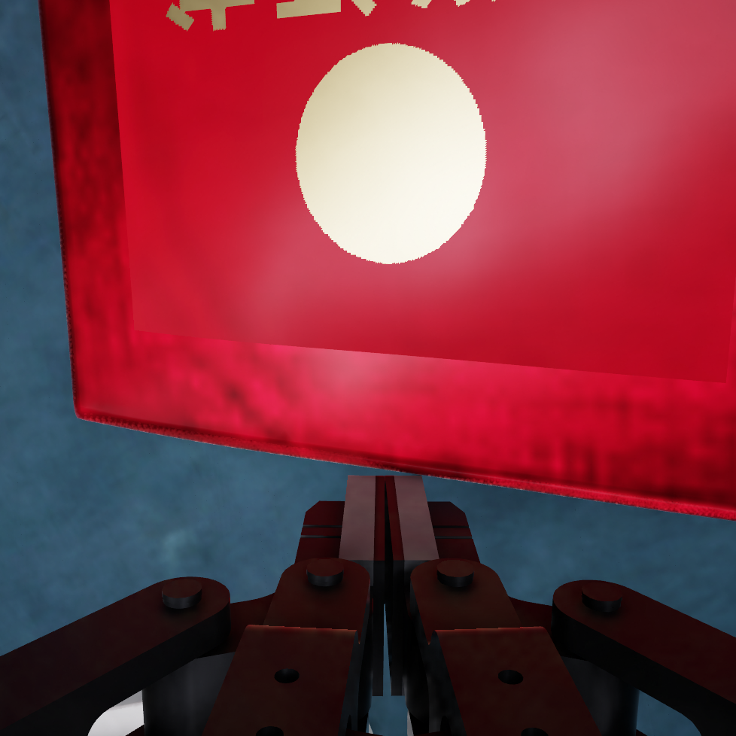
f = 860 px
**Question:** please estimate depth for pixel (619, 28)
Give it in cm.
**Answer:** 12.7 centimetres

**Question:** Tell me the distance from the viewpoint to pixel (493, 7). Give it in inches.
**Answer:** 5.3 inches

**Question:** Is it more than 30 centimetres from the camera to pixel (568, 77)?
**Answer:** no

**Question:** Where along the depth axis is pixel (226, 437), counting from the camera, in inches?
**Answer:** 6.7 inches

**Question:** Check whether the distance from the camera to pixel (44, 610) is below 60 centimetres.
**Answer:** yes

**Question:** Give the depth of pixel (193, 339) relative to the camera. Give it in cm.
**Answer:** 17.0 centimetres

